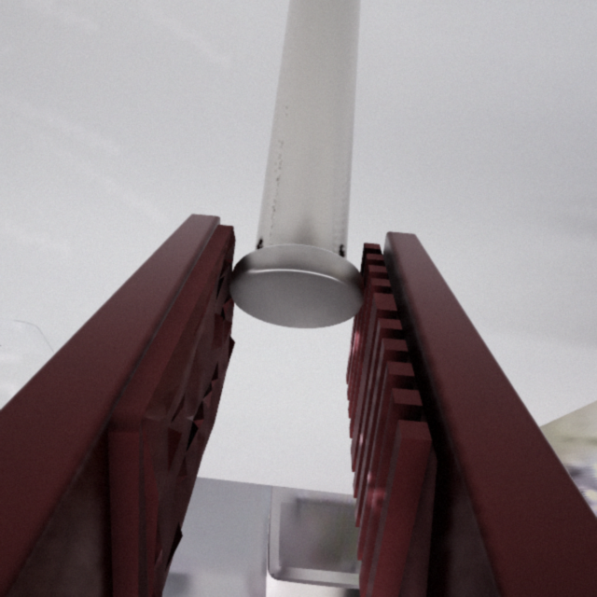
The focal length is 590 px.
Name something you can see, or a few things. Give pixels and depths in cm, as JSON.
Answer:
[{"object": "silver metal pin", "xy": [319, 96], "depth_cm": 8.0}]

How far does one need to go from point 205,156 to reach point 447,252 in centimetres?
13.3

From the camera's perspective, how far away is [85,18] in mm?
195

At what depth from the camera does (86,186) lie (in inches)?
11.06

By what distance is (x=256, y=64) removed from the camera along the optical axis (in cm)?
20.7

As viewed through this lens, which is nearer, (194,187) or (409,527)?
(409,527)

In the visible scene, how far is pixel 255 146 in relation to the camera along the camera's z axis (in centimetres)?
24.5

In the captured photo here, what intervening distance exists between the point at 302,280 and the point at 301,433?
0.638 m

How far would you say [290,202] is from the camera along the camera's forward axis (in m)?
0.072

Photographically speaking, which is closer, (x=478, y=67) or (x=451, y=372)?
(x=451, y=372)

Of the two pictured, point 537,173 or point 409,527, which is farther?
point 537,173

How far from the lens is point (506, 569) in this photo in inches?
1.11

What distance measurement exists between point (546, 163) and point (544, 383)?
0.906 feet

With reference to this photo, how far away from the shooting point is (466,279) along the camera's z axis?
0.329 metres

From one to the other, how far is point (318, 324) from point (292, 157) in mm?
22

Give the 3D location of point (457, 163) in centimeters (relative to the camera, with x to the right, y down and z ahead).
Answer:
(6.6, -5.6, 24.4)

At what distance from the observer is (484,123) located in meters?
0.222

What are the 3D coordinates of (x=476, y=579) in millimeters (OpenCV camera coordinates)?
(9, 15, 31)
